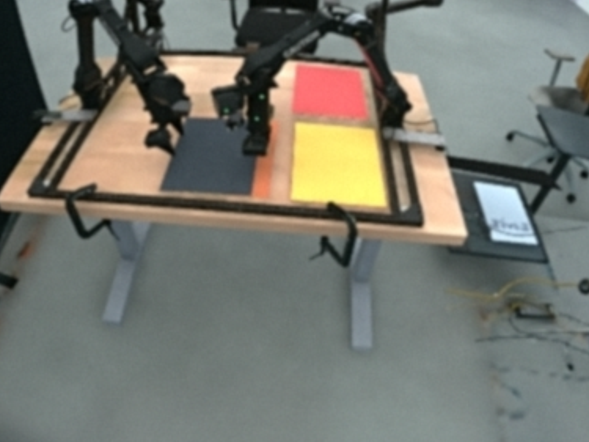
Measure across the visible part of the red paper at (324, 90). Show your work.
Real size ≈ 22.8 cm
Opposite edges: (293, 88), (364, 94)
Size in the image = √((364 - 293)² + (94 - 88)²) = 71 px
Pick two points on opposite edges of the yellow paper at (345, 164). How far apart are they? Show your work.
Real size ≈ 22.6 cm
Opposite edges: (293, 161), (380, 167)
Size in the image = √((380 - 293)² + (167 - 161)²) = 87 px
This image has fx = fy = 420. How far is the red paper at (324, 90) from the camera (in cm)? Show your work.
Distance from the camera = focal length × real size / size in the image = 420 × 22.8 / 71 = 134.9 cm
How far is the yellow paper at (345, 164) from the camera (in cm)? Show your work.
Distance from the camera = focal length × real size / size in the image = 420 × 22.6 / 87 = 109.1 cm
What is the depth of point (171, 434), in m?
1.307
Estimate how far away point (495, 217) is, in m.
1.843
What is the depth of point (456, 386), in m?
1.520
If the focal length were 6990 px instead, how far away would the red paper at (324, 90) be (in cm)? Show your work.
Distance from the camera = focal length × real size / size in the image = 6990 × 22.8 / 71 = 2244.7 cm
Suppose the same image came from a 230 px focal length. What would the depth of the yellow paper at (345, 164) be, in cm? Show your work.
Distance from the camera = focal length × real size / size in the image = 230 × 22.6 / 87 = 59.7 cm
